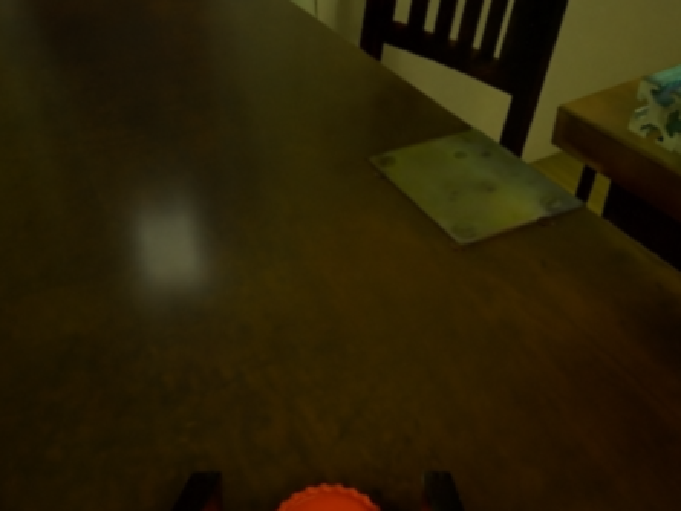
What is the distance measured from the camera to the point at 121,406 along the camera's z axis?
0.205 metres

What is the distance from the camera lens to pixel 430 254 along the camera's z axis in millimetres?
263

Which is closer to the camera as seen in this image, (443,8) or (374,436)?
(374,436)

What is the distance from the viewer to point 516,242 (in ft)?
0.883

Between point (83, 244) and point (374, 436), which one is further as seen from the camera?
point (83, 244)

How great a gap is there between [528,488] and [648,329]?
0.083 meters

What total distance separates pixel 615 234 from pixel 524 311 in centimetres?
6.6

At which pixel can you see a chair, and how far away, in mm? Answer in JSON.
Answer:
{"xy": [534, 5], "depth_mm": 870}

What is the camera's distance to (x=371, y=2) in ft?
3.563

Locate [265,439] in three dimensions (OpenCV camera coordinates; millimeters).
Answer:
(-22, 55, 195)

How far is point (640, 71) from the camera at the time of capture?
1.772 meters

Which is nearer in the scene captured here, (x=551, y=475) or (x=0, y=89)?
(x=551, y=475)

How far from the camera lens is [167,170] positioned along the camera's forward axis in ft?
1.036

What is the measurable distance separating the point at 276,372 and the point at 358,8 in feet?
3.878

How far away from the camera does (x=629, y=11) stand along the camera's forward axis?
162.8 cm

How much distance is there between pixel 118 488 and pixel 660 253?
0.383 metres

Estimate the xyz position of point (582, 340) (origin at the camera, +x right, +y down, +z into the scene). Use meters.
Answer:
(0.083, 0.029, 0.225)

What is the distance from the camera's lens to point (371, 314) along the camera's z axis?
0.776 ft
